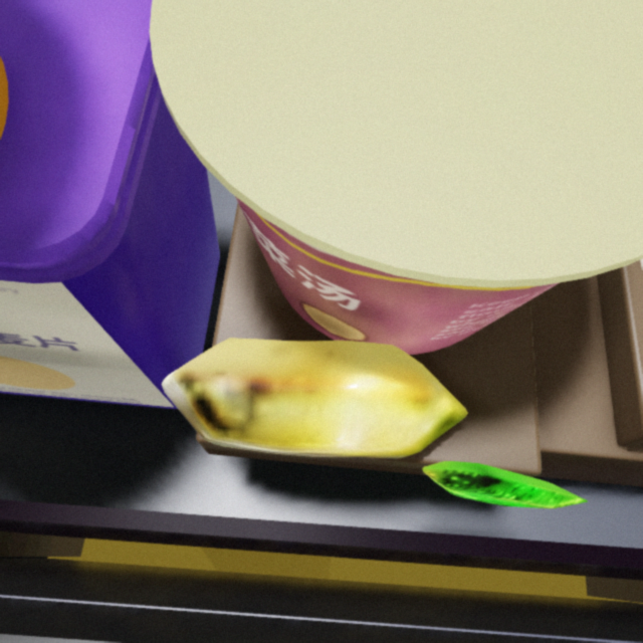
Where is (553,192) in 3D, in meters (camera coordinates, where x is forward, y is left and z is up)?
(0.122, -0.051, 0.028)

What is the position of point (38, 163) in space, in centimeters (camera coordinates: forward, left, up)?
(14.4, 7.3, 4.1)

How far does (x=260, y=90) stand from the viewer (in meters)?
0.130

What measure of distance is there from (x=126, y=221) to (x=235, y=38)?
0.181 feet

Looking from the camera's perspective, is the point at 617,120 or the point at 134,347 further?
the point at 134,347

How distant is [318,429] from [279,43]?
4.27 inches

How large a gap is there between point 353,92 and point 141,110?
2.52 inches

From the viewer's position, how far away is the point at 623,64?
13.9 cm

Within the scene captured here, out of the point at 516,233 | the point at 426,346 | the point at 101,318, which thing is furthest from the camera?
the point at 426,346

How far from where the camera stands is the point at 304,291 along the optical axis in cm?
18.0

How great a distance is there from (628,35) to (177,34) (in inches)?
4.51

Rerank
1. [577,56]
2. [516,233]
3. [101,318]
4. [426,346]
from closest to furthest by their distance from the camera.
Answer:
1. [516,233]
2. [577,56]
3. [101,318]
4. [426,346]

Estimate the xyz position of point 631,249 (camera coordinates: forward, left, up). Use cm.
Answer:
(11.8, -6.6, 1.5)

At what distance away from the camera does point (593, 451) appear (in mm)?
240

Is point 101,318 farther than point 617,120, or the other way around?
point 101,318

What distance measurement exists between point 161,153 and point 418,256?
0.115m

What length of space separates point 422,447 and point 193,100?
0.424 ft

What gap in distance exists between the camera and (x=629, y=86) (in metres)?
0.136

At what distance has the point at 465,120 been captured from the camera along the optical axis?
0.424 ft

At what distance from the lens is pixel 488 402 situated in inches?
8.49

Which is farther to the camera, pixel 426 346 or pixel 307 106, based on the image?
pixel 426 346

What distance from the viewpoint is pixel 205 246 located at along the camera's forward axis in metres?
0.289

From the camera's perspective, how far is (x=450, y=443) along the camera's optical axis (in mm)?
209
